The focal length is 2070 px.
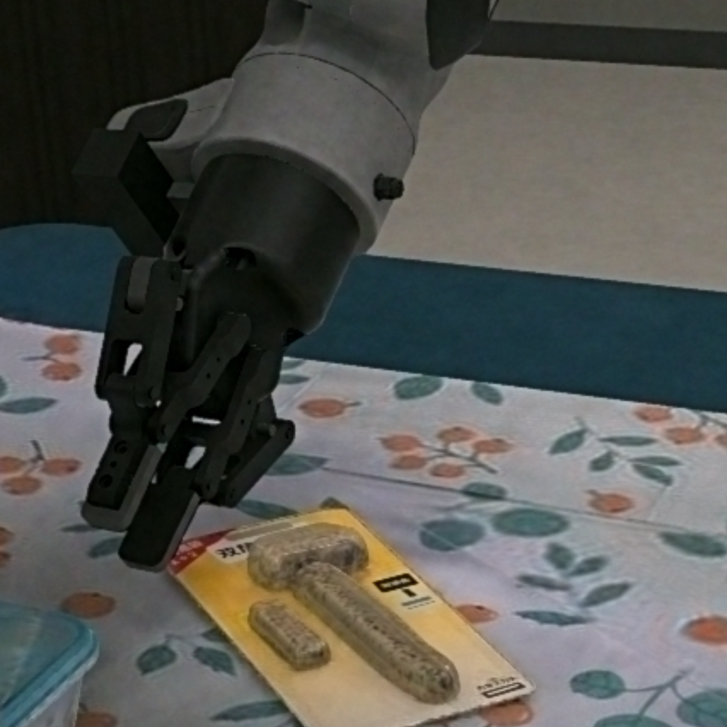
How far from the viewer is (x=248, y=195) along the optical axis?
2.861 feet

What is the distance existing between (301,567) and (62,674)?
0.173 meters

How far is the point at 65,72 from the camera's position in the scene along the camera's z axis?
1.632m

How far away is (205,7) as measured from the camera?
167.8 cm

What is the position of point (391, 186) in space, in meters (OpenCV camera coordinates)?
(0.011, -0.074, 0.890)

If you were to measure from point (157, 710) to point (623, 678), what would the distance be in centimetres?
19.2

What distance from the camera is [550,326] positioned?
48.24 inches

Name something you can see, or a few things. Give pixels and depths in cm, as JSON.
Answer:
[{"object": "yellow package", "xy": [355, 628], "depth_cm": 87.2}]

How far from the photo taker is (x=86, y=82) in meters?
1.645

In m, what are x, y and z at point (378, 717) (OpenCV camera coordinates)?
(0.006, 0.141, 0.825)

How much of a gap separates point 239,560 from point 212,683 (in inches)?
4.18

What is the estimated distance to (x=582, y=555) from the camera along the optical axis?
95.6 cm

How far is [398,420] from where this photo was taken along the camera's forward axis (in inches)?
43.44

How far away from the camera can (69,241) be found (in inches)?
55.09
